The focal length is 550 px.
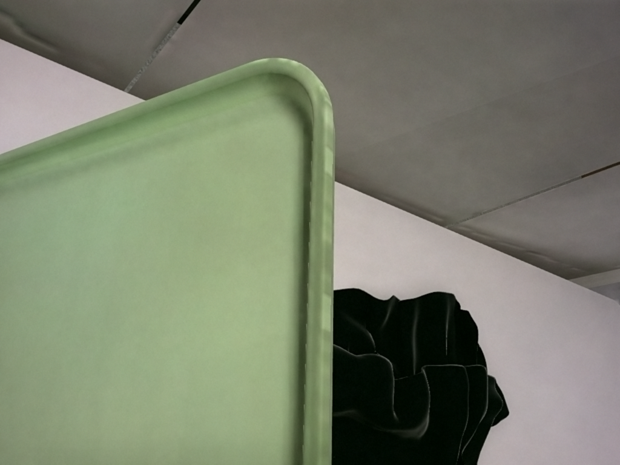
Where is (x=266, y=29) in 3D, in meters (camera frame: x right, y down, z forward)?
(-0.030, -0.140, 0.378)

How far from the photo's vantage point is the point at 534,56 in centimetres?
38.9

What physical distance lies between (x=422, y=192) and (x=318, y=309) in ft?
1.476

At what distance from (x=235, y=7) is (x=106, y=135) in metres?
0.160

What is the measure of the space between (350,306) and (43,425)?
0.318 metres

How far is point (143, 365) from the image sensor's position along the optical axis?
7.92 inches

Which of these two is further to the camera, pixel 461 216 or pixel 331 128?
pixel 461 216

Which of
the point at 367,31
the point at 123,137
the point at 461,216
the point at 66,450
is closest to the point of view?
the point at 66,450

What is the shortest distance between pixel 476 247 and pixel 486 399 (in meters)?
0.204

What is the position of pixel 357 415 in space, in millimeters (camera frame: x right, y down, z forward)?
(39, 150, 447)

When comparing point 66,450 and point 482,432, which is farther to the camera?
point 482,432

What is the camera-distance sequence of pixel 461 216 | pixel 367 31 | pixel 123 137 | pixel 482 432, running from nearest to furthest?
pixel 123 137, pixel 367 31, pixel 482 432, pixel 461 216

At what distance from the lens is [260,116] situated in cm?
21.7

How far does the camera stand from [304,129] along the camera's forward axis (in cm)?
20.3

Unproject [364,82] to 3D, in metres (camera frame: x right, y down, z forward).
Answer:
(0.042, -0.116, 0.423)

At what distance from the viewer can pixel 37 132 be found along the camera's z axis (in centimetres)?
36.6

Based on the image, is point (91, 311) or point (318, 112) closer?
point (318, 112)

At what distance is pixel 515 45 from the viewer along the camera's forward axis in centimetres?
38.0

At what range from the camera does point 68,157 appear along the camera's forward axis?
26.4cm

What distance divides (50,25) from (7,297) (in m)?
0.221

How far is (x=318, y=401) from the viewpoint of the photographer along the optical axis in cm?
14.7

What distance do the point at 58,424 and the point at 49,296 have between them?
58 millimetres

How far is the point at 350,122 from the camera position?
470 millimetres
